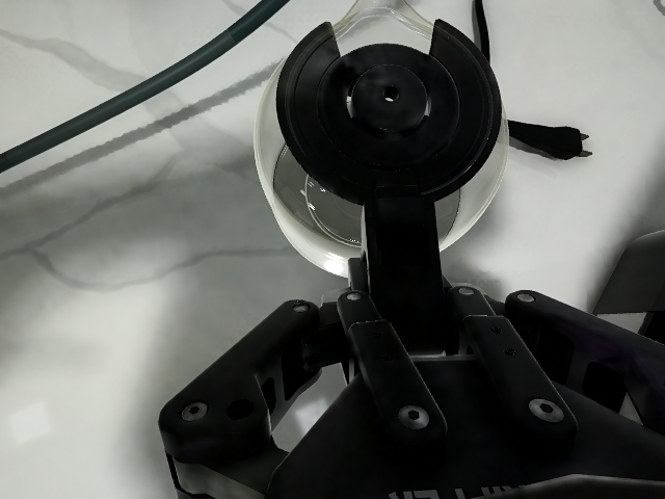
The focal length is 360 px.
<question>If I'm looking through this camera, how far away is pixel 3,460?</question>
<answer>0.204m.</answer>
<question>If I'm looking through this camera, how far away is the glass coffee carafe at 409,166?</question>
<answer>0.144m.</answer>
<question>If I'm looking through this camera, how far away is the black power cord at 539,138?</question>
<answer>0.228m.</answer>
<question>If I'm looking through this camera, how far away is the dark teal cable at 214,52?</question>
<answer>0.189m.</answer>
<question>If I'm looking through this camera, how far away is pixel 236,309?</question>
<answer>0.224m.</answer>
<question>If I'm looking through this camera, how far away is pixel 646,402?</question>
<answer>0.081m.</answer>
